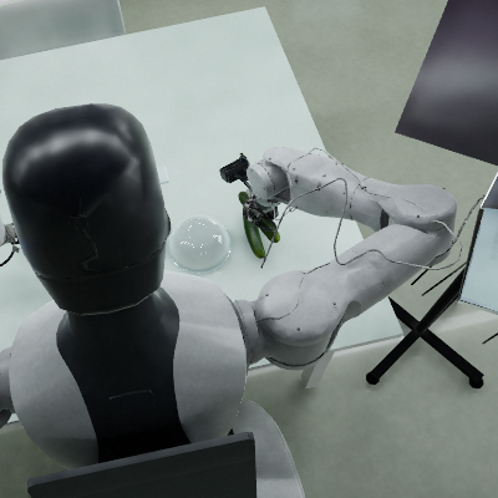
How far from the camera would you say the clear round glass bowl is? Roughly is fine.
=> 1.4 meters
